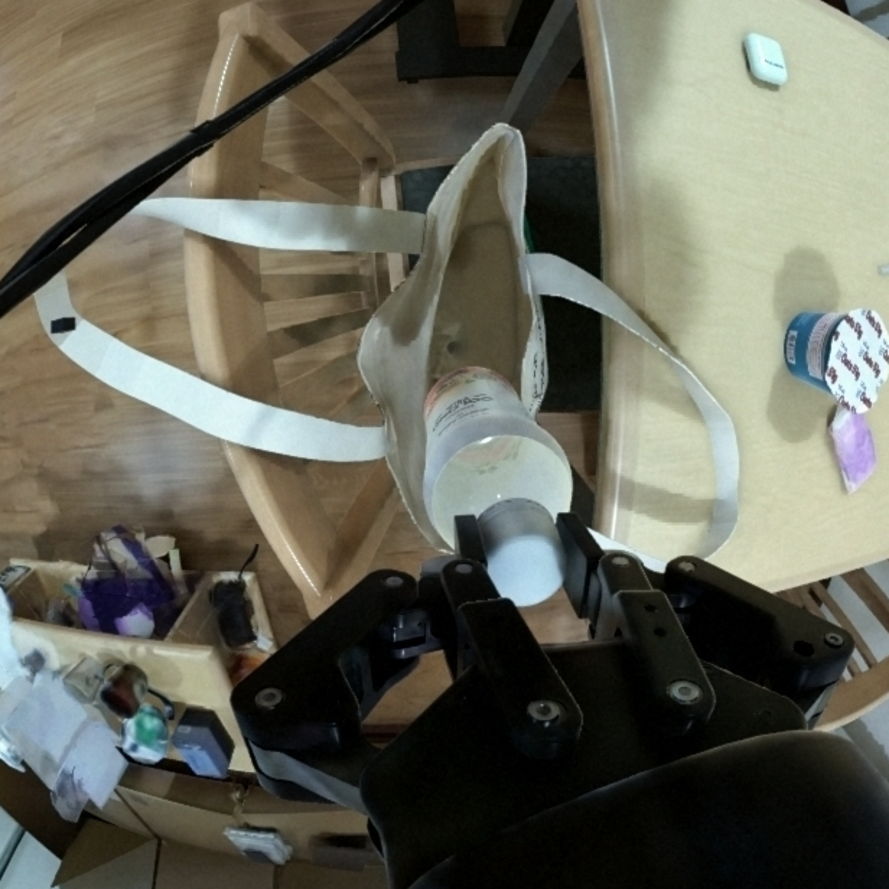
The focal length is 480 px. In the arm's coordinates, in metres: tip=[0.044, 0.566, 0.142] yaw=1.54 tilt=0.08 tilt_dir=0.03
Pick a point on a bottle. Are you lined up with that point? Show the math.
Bottle: at (484, 448)
Where the gripper would land: (470, 412)
Gap right in the picture ≈ -0.009 m, ignoring height (the point only appears right of the landing spot because of the viewpoint)
Gap up in the picture ≈ 0.026 m, ignoring height (the point only appears below the landing spot because of the viewpoint)
Picture right, in the arm's axes = (cos(yaw), sin(yaw)) = (cos(1.54), sin(1.54)) = (0.031, 1.000)
Picture up, in the arm's axes = (-sin(yaw), cos(yaw)) = (-1.000, 0.031)
Move = gap right * picture right + gap up * picture up = -0.009 * (0.031, 1.000) + 0.026 * (-1.000, 0.031) = (-0.026, -0.008) m
New position = tip + move = (0.044, 0.566) + (-0.026, -0.008) = (0.018, 0.558) m
Length of the move = sqrt((-0.026)^2 + (-0.008)^2) = 0.027 m
Lined up (within 0.02 m)? 0.027 >= 0.02, so no
